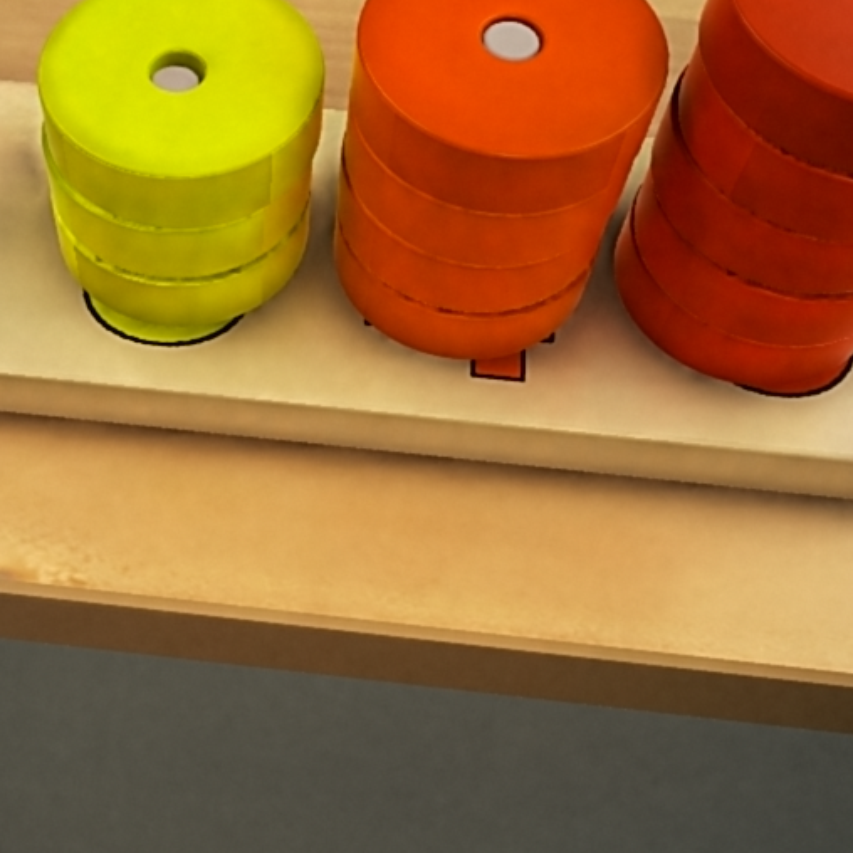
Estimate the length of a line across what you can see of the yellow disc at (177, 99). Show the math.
Actual span: about 3.6 cm
Edges: (40, 99), (324, 99)
Span in the image = 324 - 40 = 284 px
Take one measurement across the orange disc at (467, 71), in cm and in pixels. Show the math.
Actual span: about 3.6 cm
Edges: (354, 60), (663, 91)
Span in the image = sqrt((663 - 354)^2 + (91 - 60)^2) = 311 px
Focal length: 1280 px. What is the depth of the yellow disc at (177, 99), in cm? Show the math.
Depth = focal length * actual span / span in the image = 1280 * 3.6 / 284 = 16.2 cm
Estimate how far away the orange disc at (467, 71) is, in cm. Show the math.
Depth = focal length * actual span / span in the image = 1280 * 3.6 / 311 = 14.8 cm
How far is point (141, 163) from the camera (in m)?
0.156
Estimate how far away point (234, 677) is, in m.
0.195
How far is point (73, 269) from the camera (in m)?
0.184
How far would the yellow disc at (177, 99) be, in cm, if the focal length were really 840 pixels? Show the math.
Depth = focal length * actual span / span in the image = 840 * 3.6 / 284 = 10.6 cm
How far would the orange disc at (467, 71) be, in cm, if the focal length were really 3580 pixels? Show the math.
Depth = focal length * actual span / span in the image = 3580 * 3.6 / 311 = 41.4 cm
